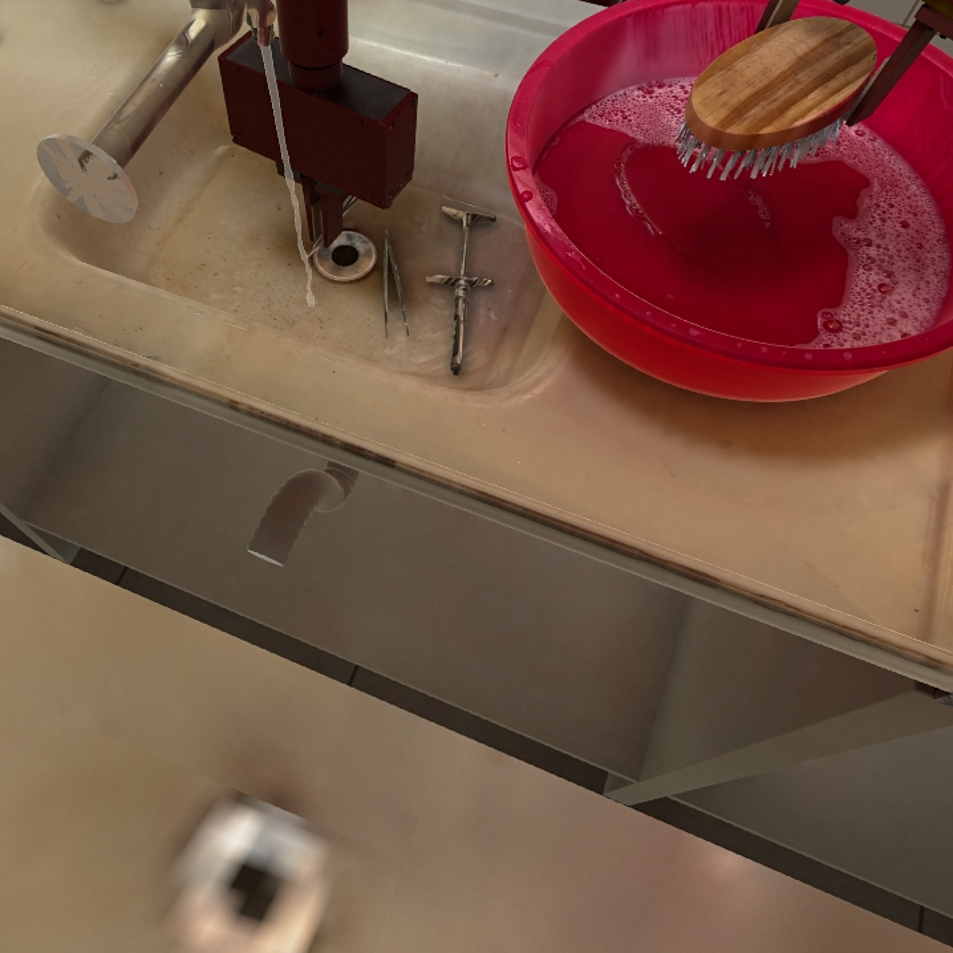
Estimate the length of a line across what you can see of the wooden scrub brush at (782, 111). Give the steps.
True span: about 7.7 cm
Edge pixels: (743, 41), (806, 153)
Span in pixels = sqrt((806 - 743)^2 + (153 - 41)^2) = 129 px
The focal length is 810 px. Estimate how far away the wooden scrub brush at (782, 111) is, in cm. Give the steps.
Distance from the camera = focal length * true span / span in pixels = 810 * 7.7 / 129 = 48.3 cm
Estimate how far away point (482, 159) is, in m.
0.757
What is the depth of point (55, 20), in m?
0.756
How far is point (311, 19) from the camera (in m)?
0.510
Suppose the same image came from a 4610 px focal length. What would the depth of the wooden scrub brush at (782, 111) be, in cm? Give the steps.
Distance from the camera = focal length * true span / span in pixels = 4610 * 7.7 / 129 = 275.2 cm
